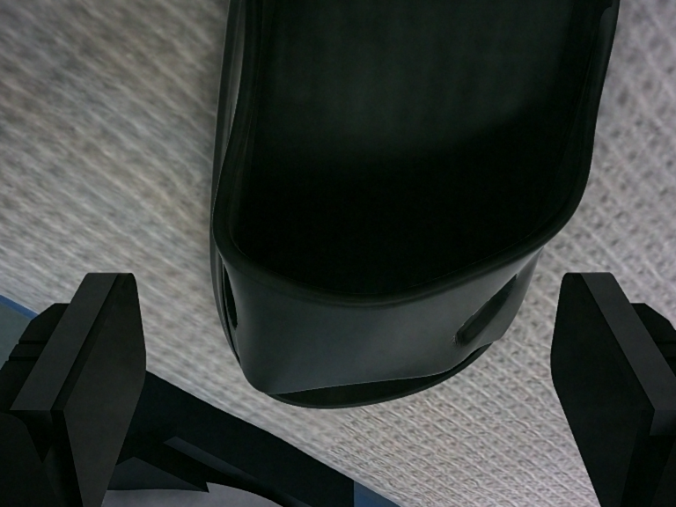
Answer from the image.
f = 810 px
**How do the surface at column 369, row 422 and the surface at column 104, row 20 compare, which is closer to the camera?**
The surface at column 104, row 20

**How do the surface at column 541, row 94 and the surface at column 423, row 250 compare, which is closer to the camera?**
The surface at column 541, row 94

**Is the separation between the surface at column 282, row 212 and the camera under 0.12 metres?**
No

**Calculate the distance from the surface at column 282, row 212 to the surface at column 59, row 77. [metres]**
Approx. 0.08 metres

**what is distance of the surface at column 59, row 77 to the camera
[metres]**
Approx. 0.24 metres

